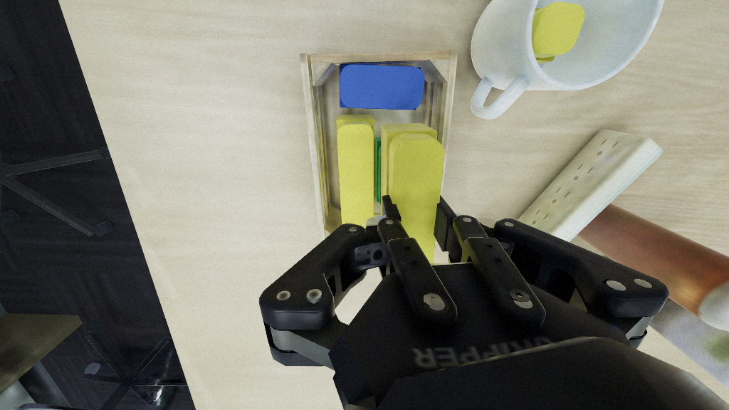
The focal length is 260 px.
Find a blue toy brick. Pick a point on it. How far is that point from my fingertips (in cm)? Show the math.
Where the fingertips would meet: at (410, 207), depth ≈ 17.4 cm
Blue toy brick: at (359, 84), depth ≈ 18.1 cm
Forward = object depth - fingertip depth = 18.1 - 17.4 = 0.7 cm
Right of the fingertips ≈ -3.4 cm
Down from the fingertips ≈ -8.7 cm
Straight-line distance = √(forward² + right² + down²) = √(0.7² + (-3.4)² + (-8.7)²) = 9.4 cm
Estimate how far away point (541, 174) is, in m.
0.28
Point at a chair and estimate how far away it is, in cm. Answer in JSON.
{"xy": [130, 378], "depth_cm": 131.1}
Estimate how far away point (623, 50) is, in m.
0.16
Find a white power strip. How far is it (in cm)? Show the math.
Pixel: (576, 188)
Edge pixels: (568, 163), (609, 204)
Span in the image = √((609 - 568)² + (204 - 163)²) = 58 px
True span ≈ 5.5 cm
Depth = focal length · true span / span in the image = 260 · 5.5 / 58 = 24.7 cm
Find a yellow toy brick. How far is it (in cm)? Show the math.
Pixel: (357, 160)
Edge pixels: (338, 171), (373, 171)
Span in the image = 373 - 338 = 35 px
True span ≈ 2.8 cm
Depth = focal length · true span / span in the image = 260 · 2.8 / 35 = 20.8 cm
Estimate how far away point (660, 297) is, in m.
0.08
